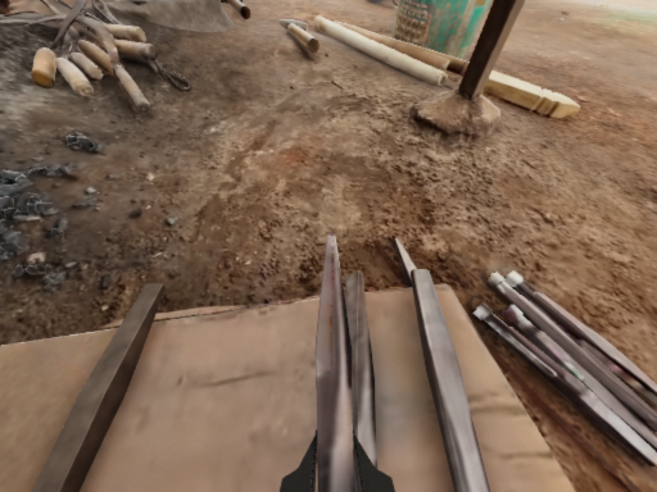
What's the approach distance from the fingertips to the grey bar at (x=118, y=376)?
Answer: 4.2 centimeters
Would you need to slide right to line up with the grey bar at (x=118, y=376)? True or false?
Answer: false
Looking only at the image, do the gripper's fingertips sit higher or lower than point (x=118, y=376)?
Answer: lower
